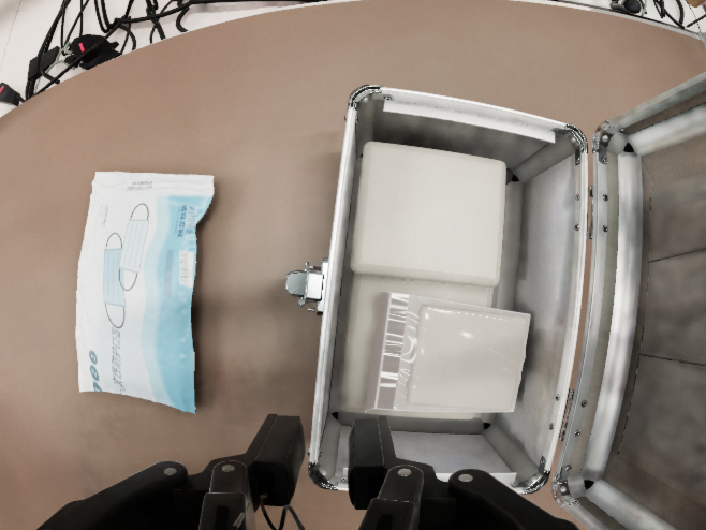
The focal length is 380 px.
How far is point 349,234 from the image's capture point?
313mm

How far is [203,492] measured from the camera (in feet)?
0.305

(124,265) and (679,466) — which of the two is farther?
(124,265)

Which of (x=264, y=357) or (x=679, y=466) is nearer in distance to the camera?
(x=679, y=466)

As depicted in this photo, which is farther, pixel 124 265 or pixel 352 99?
pixel 124 265

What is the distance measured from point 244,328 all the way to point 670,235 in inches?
13.24

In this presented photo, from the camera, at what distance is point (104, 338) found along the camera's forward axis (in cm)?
30.5

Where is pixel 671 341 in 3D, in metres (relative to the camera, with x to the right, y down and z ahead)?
(0.178, 0.042, 0.153)

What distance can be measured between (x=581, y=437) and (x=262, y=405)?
0.268 metres

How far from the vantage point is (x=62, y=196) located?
338mm

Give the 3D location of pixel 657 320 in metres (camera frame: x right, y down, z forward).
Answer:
(0.178, 0.031, 0.167)

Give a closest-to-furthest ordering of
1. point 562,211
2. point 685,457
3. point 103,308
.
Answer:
point 685,457 → point 562,211 → point 103,308

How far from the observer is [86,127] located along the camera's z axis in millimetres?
340

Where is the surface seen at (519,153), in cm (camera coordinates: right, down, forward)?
(13.3, -9.0, 27.3)

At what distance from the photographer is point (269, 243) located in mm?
331

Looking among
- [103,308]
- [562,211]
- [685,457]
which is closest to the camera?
[685,457]

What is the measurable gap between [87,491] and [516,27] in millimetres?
750

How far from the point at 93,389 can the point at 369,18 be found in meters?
0.482

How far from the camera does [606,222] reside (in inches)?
7.75

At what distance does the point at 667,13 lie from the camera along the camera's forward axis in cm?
34.5

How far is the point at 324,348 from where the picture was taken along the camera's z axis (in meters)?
0.206

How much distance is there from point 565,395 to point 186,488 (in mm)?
217

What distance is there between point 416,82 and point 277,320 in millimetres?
263
